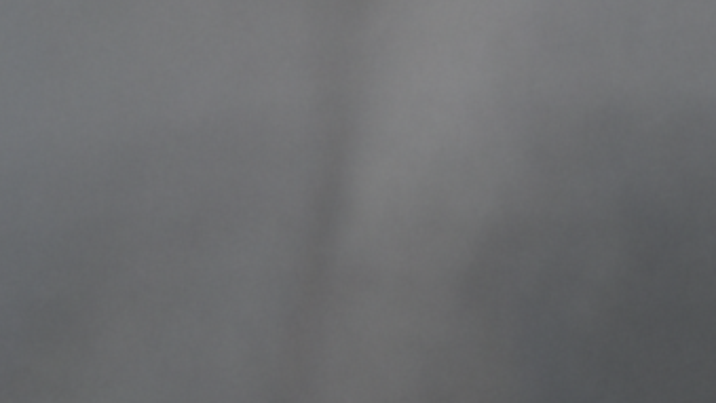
> How much distance separates the camera from pixel x=123, y=351?
about 7.7 cm
> What's the length of the vector from pixel x=415, y=193 to pixel x=712, y=296?
about 1.4 cm
> Let me know the depth of pixel x=391, y=136.
about 7.3 cm
> how far is pixel x=641, y=353 from pixel x=423, y=89 in real life
about 1.5 cm
> is the camera less than 3 cm away from pixel x=423, y=89
no
> What's the as-the-crow-flies distance from pixel x=391, y=136 to pixel x=146, y=349?
about 1.4 cm
